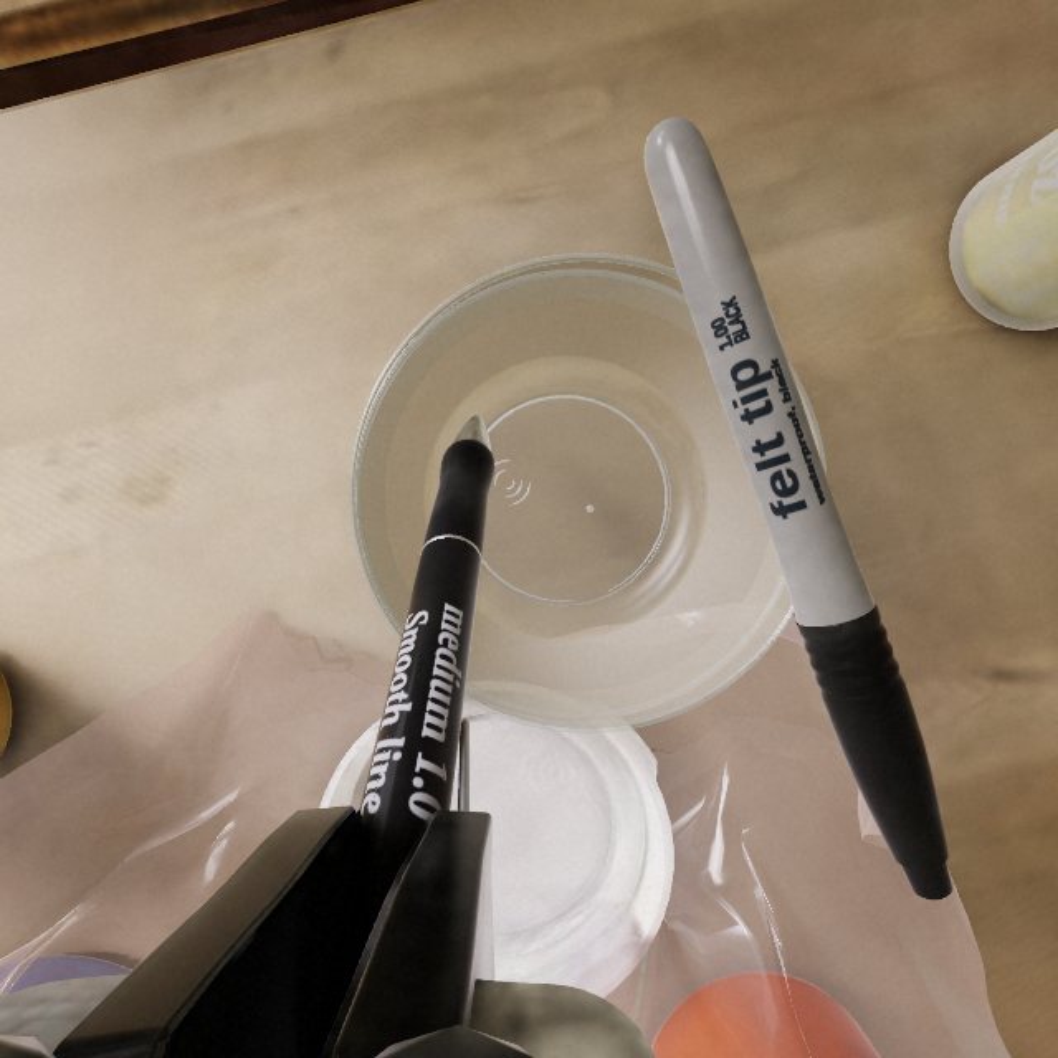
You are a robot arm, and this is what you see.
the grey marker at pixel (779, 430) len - 85 mm
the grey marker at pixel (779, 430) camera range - 96 mm
